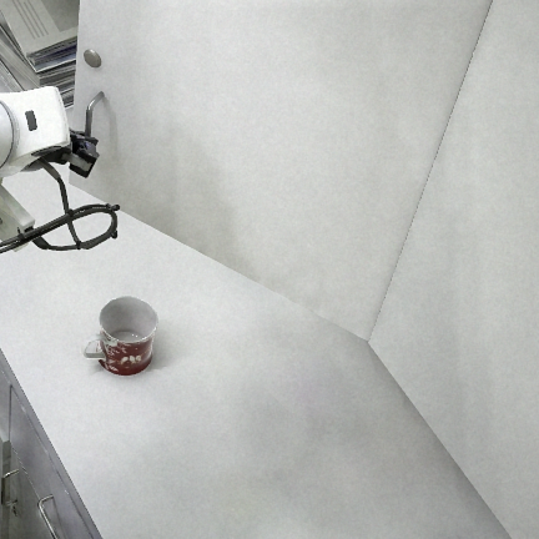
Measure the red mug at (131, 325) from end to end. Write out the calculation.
True span: about 12.8 cm
Edges: (106, 369), (146, 301)
Span in the image = sqrt((146 - 106)^2 + (369 - 301)^2) = 79 px
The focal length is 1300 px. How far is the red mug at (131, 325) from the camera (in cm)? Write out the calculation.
Distance from the camera = focal length * true span / span in the image = 1300 * 12.8 / 79 = 210.6 cm
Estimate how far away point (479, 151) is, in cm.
128.9
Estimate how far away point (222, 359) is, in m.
2.150
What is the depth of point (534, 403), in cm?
133.7
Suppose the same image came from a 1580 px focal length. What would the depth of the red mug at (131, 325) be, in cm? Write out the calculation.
Distance from the camera = focal length * true span / span in the image = 1580 * 12.8 / 79 = 256.0 cm
